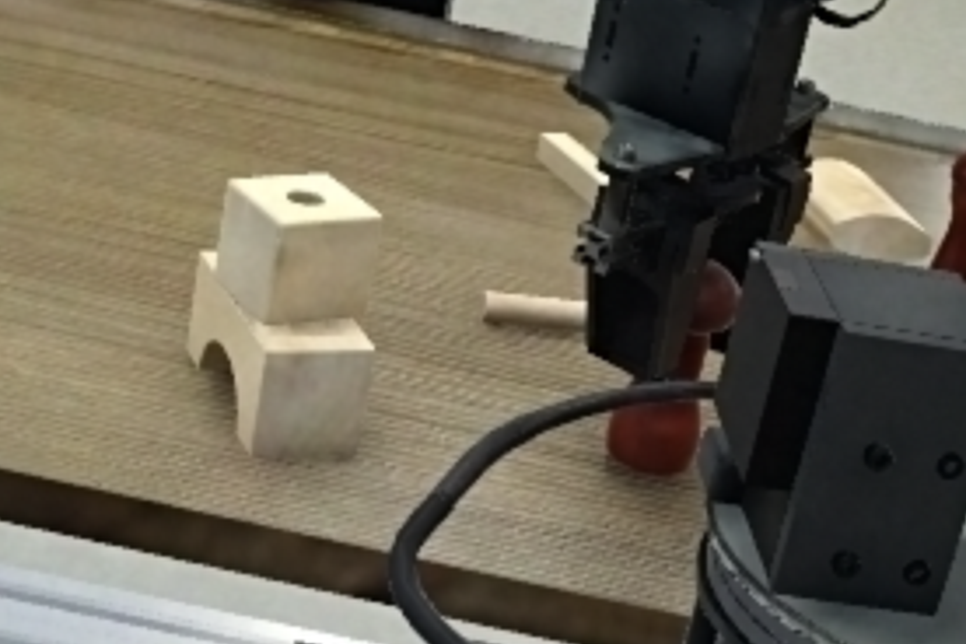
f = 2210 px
Operator: Measure the width of the cube near (x=288, y=236) from the image. A rough figure will do. Answer in a sentence.
Robot: Width-wise, the cube near (x=288, y=236) comes in at 4 cm.
Operator: From the camera's point of view, which is nearer: the dark red wooden pin near (x=957, y=253) or the wooden block near (x=327, y=379)? Answer in a sentence.
Robot: Measured from the camera, the closer of the dark red wooden pin near (x=957, y=253) and the wooden block near (x=327, y=379) is the wooden block.
Operator: Need the farther of the wooden round dowel and the cube near (x=288, y=236) from the camera. Answer in a sentence.
Robot: Of the pair the wooden round dowel and the cube near (x=288, y=236), the one farther out is the wooden round dowel.
